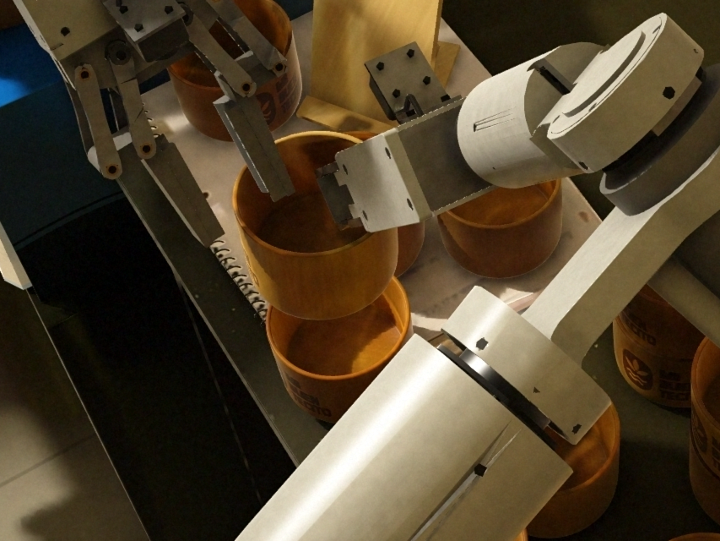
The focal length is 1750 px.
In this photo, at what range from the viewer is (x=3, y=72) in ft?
4.004

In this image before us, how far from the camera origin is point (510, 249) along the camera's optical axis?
1.088m

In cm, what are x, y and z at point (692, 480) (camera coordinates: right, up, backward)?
(19.3, -12.2, -101.3)

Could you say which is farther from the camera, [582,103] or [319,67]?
[319,67]

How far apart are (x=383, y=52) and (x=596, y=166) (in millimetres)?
584

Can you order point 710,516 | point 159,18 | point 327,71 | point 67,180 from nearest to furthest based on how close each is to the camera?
point 159,18, point 710,516, point 327,71, point 67,180

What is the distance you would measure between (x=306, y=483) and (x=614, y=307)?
0.117 metres

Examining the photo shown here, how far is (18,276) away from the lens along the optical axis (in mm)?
1370

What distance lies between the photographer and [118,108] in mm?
866

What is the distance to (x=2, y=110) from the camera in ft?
3.958

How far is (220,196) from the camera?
118.7cm

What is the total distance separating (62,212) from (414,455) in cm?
79.7

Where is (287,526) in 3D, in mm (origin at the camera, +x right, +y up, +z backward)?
(-24, -83, -568)

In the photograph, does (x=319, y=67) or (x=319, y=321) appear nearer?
(x=319, y=321)

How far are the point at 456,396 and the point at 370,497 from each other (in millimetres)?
42

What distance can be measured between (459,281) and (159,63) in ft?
1.123

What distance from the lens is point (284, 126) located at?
3.984 ft

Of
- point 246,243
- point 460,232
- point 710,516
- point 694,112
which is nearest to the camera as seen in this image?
point 694,112

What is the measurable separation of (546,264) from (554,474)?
21.97 inches

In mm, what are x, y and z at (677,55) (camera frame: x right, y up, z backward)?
(104, 70, -570)

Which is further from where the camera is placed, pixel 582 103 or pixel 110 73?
pixel 110 73

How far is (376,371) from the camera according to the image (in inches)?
40.47

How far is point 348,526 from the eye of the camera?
0.558 m
